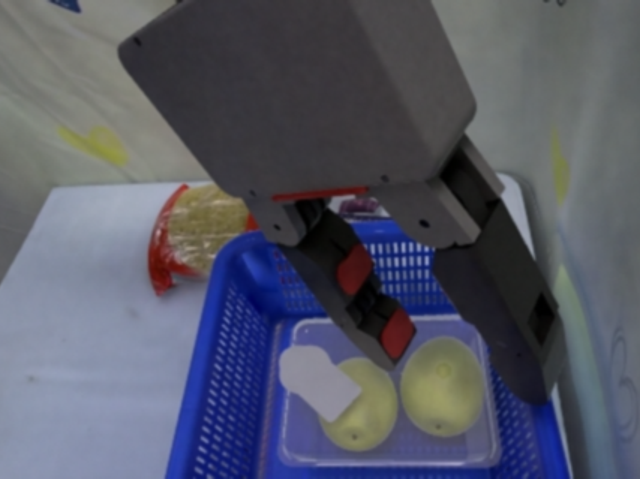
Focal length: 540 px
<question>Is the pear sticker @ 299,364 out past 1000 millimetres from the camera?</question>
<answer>no</answer>
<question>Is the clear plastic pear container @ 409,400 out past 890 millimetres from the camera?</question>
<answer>no</answer>
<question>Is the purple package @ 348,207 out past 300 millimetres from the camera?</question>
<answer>yes</answer>
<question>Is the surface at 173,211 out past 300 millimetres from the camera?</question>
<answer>yes</answer>
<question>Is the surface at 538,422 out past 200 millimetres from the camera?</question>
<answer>yes</answer>
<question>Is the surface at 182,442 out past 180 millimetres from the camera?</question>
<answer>yes</answer>
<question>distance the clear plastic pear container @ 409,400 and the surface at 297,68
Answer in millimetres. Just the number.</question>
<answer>282</answer>
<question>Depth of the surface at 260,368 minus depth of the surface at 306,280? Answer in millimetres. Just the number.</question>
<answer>131</answer>
